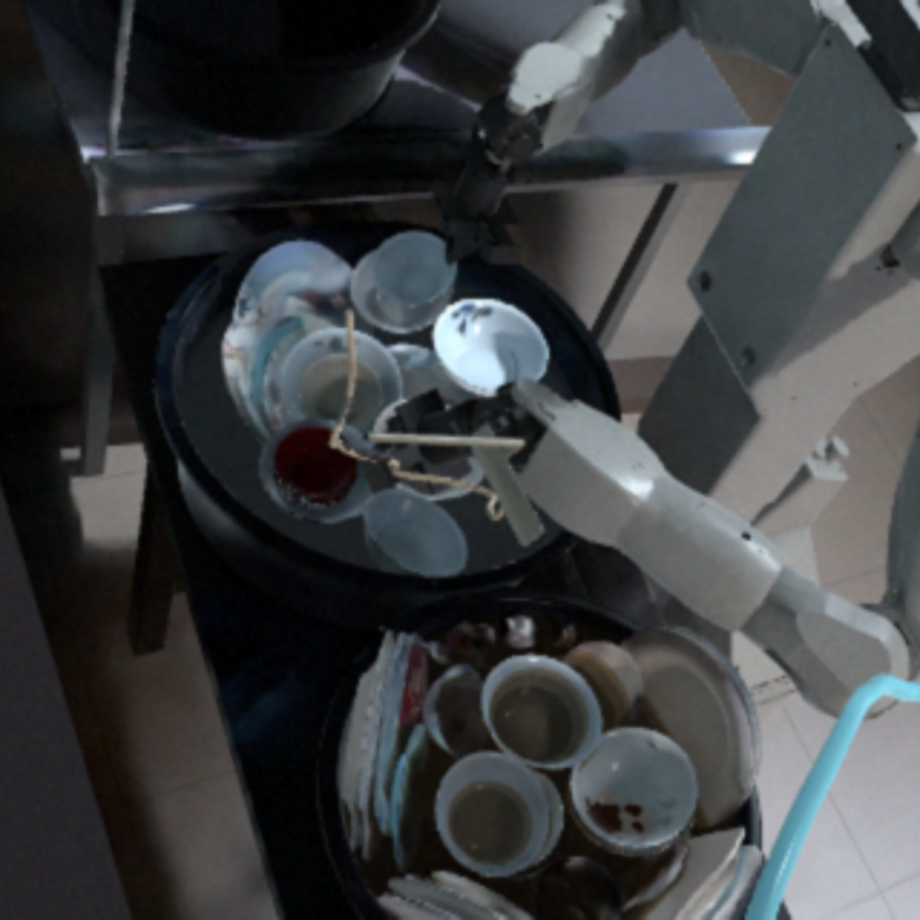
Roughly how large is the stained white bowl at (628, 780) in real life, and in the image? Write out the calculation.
Actual size: about 14.2 cm
Edge pixels: (592, 830), (678, 745)
Size in the image = sqrt((678 - 592)^2 + (830 - 745)^2) = 121 px
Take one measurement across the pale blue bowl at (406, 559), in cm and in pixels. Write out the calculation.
Actual size: about 11.6 cm
Edge pixels: (365, 531), (460, 531)
Size in the image = 460 - 365 = 95 px
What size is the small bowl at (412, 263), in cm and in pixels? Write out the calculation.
Actual size: about 10.5 cm
Edge pixels: (377, 289), (445, 250)
Size in the image = sqrt((445 - 377)^2 + (289 - 250)^2) = 78 px
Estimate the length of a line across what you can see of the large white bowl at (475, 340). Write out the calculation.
Actual size: about 13.9 cm
Edge pixels: (440, 359), (536, 329)
Size in the image = sqrt((536 - 440)^2 + (359 - 329)^2) = 101 px
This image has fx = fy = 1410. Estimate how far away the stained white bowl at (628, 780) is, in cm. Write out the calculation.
Distance = focal length * actual size / size in the image = 1410 * 14.2 / 121 = 165.5 cm
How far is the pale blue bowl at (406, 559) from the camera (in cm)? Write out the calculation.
Distance = focal length * actual size / size in the image = 1410 * 11.6 / 95 = 172.2 cm
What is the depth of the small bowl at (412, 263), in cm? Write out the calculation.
Distance = focal length * actual size / size in the image = 1410 * 10.5 / 78 = 189.8 cm
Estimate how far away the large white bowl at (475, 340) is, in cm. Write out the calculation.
Distance = focal length * actual size / size in the image = 1410 * 13.9 / 101 = 194.0 cm
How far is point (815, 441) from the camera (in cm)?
194.8
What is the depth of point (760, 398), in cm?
174.3
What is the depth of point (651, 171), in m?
2.24
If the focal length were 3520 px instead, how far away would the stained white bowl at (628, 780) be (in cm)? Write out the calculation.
Distance = focal length * actual size / size in the image = 3520 * 14.2 / 121 = 413.1 cm
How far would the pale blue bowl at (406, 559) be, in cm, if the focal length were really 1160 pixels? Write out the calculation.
Distance = focal length * actual size / size in the image = 1160 * 11.6 / 95 = 141.6 cm
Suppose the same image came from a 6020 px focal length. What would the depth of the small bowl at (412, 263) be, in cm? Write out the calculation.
Distance = focal length * actual size / size in the image = 6020 * 10.5 / 78 = 810.4 cm
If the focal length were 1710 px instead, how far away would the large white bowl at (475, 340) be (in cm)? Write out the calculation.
Distance = focal length * actual size / size in the image = 1710 * 13.9 / 101 = 235.3 cm
